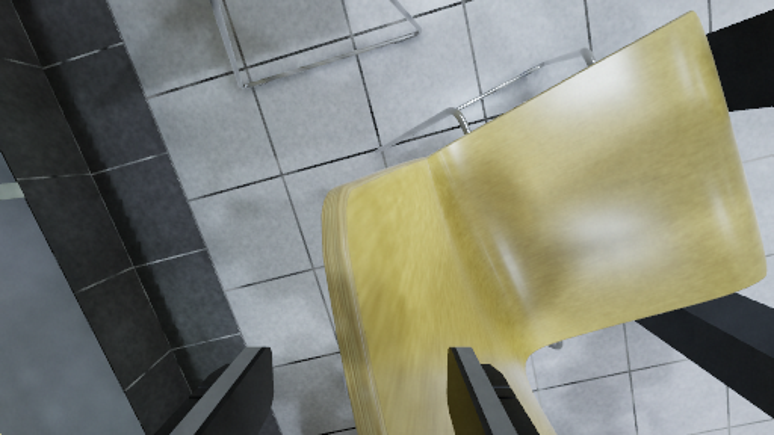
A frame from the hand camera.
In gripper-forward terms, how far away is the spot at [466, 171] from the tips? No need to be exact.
37 cm.
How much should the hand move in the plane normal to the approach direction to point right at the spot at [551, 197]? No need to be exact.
Right: 25 cm, then up: 4 cm.
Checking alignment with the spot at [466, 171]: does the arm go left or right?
Right.
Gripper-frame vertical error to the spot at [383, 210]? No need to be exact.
Up: 5 cm.
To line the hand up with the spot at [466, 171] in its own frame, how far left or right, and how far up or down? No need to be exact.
Right: 13 cm, then up: 8 cm.
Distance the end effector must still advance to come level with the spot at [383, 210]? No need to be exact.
4 cm.
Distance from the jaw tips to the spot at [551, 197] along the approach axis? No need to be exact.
36 cm.
